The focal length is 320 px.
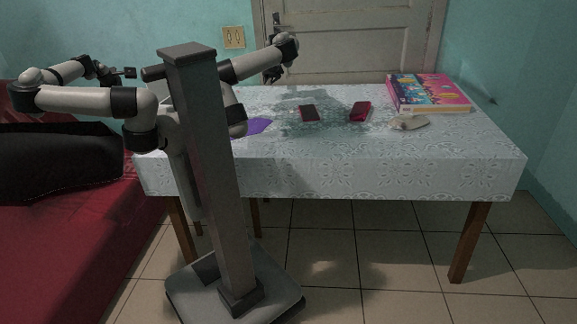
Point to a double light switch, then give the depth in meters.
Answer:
(230, 39), 1.742 meters

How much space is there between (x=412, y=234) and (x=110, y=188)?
171.2 centimetres

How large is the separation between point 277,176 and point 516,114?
1.50 meters

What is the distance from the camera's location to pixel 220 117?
34.48 inches

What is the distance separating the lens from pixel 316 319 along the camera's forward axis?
1.46 m

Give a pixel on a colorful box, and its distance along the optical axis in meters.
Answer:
[425, 86], 1.579 meters

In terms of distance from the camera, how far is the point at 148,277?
1.71 metres

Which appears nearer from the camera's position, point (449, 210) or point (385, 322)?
point (385, 322)

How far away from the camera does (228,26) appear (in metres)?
1.71

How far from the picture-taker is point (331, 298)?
5.073 ft

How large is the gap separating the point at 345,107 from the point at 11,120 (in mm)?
2110

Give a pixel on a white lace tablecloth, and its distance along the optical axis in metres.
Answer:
(445, 150), 1.186 metres

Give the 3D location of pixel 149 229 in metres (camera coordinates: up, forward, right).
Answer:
(-0.396, 1.872, -0.811)

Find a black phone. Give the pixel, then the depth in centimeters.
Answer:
[306, 111], 151.3 centimeters

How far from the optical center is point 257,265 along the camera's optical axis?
59.16 inches

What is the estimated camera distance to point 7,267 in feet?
4.45

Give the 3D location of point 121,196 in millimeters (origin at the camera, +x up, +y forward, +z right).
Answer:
(-183, 1697, -883)

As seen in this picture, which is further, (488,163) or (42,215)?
(42,215)

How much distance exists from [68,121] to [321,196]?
1.73m

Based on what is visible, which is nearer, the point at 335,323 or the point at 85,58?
the point at 85,58

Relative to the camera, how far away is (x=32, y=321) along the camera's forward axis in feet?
3.80
